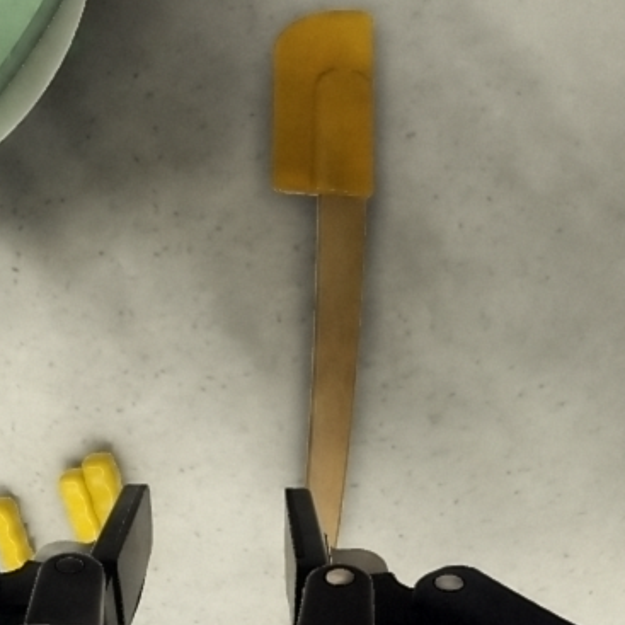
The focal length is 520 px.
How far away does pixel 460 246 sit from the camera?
0.19 metres

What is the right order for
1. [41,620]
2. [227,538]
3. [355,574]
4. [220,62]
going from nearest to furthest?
[41,620], [355,574], [220,62], [227,538]

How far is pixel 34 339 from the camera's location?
173 millimetres

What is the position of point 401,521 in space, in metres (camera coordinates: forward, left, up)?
(0.201, -0.038, -0.087)

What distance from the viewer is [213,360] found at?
0.599 ft

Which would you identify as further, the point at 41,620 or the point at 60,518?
the point at 60,518

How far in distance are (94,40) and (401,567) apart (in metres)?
0.25

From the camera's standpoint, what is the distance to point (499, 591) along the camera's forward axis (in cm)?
7.7

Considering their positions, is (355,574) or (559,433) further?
(559,433)

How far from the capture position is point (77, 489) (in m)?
0.17

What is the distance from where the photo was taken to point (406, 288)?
0.19 meters

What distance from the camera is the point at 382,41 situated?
177 millimetres

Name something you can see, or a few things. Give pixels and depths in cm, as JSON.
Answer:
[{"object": "spatula", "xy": [309, 109], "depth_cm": 17.1}]

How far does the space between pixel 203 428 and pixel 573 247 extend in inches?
6.44

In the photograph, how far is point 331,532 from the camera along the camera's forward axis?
0.619 feet

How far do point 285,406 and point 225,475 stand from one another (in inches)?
1.41

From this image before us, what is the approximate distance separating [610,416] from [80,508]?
0.740 feet

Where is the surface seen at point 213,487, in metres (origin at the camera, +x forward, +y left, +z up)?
(0.189, 0.036, -0.068)
